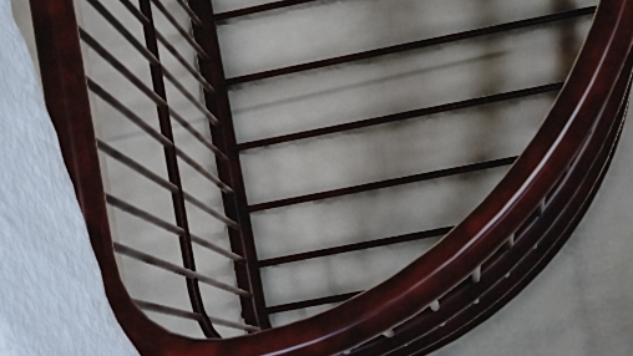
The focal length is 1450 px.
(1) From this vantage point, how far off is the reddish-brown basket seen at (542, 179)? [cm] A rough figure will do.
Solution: Roughly 49 centimetres
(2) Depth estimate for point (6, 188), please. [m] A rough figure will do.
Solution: Roughly 0.39 metres
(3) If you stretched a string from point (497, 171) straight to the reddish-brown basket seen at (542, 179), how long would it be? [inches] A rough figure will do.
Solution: Roughly 16 inches
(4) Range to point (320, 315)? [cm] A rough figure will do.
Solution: Roughly 49 centimetres
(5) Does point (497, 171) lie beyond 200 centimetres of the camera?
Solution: No
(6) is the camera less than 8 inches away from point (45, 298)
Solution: No
